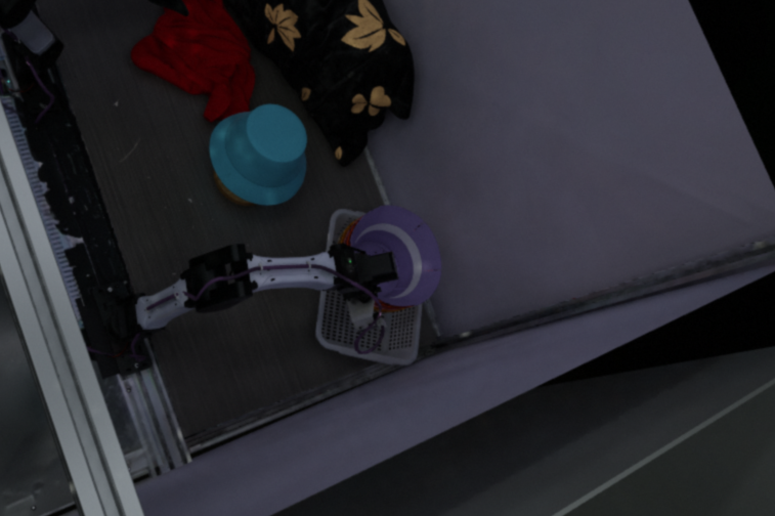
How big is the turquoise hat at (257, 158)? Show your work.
Real size: about 21.0 cm
Edge pixels: (257, 107), (257, 203)
Size in the image = 203 - 107 = 96 px
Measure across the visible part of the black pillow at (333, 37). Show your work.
Real size: about 30.4 cm
Edge pixels: (282, 75), (383, 2)
Size in the image = sqrt((383 - 282)^2 + (75 - 2)^2) = 125 px
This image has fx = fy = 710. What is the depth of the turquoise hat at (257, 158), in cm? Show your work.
Distance from the camera = focal length * real size / size in the image = 710 * 21.0 / 96 = 155.3 cm
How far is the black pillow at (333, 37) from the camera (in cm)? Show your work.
Distance from the camera = focal length * real size / size in the image = 710 * 30.4 / 125 = 172.7 cm
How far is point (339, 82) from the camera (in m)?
1.692
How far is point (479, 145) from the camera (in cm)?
157.7
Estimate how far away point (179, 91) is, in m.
1.730
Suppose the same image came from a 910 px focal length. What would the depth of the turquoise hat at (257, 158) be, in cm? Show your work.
Distance from the camera = focal length * real size / size in the image = 910 * 21.0 / 96 = 199.1 cm
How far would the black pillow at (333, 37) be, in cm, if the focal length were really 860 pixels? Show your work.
Distance from the camera = focal length * real size / size in the image = 860 * 30.4 / 125 = 209.2 cm
